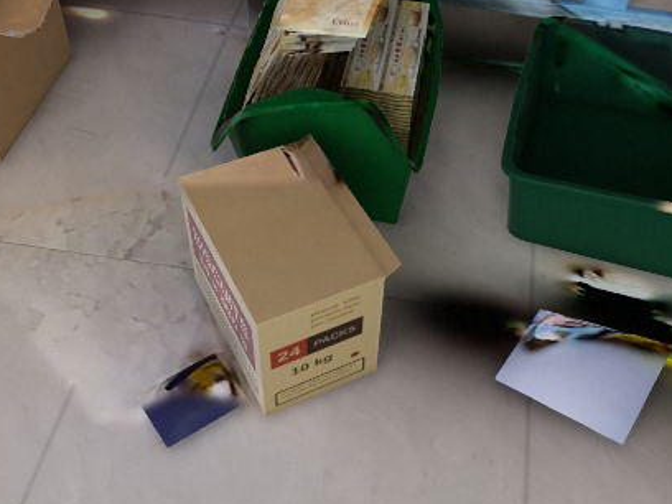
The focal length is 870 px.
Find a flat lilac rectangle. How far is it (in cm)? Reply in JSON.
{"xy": [598, 386], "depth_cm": 116.0}
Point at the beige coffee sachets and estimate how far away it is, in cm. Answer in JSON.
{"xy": [333, 2], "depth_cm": 118.2}
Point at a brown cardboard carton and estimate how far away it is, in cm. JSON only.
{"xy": [328, 356], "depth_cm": 112.4}
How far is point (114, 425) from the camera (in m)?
1.136
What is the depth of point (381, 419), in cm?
116.5
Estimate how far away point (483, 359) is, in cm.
123.8
